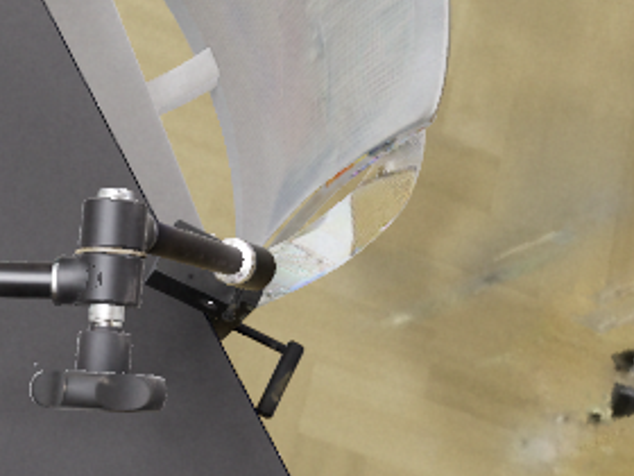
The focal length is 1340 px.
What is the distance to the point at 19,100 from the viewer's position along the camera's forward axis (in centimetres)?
98.8

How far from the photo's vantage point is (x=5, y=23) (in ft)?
3.296

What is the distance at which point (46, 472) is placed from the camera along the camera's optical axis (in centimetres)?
91.1

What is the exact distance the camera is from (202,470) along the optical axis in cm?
94.7

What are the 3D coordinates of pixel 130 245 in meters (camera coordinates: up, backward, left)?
(-0.004, -0.725, 0.101)

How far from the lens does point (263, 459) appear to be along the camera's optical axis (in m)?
0.964

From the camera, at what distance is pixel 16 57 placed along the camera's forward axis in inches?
39.32

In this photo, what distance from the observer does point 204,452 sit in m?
0.951

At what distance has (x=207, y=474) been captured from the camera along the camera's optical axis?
947 millimetres

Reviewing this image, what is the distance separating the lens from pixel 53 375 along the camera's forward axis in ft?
2.328
